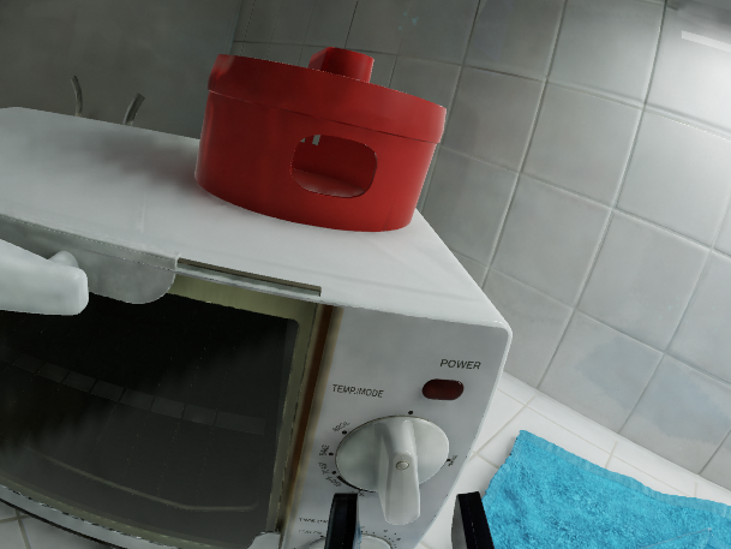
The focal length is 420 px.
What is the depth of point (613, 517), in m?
0.253
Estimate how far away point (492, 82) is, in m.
0.455
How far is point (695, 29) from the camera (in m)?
0.302
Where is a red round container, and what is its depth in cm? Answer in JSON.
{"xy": [277, 114], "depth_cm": 15.3}
